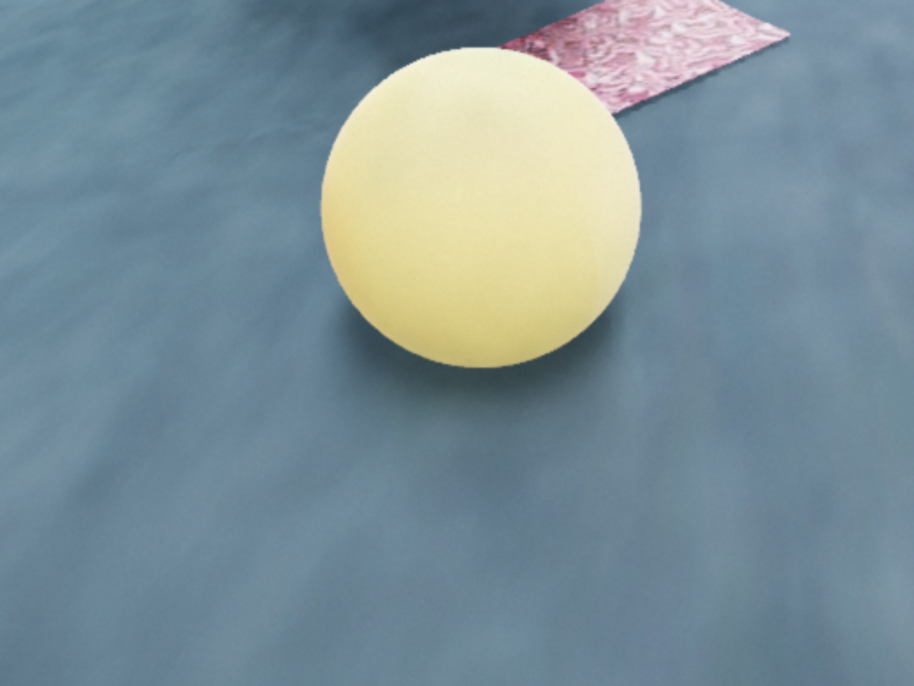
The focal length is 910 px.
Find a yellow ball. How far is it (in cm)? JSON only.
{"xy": [510, 262], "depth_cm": 15.1}
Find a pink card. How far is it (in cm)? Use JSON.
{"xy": [626, 30], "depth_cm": 28.8}
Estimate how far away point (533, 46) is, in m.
0.287
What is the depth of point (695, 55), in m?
0.271
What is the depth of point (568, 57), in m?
0.281
